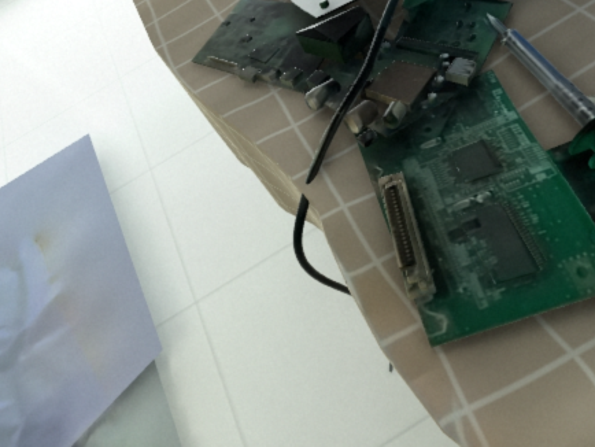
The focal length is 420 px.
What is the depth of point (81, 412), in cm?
77.4
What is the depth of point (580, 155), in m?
0.235
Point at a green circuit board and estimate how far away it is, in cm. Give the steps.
Location: (488, 172)
Endpoints: (395, 253), (563, 176)
Apparent size = sqrt((563 - 395)^2 + (253 - 176)^2) = 185 px
True size ≈ 10.1 cm
Distance = focal length * true size / apparent size = 420 * 10.1 / 185 = 22.9 cm
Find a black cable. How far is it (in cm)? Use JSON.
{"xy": [322, 147], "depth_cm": 27.1}
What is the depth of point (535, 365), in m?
0.196
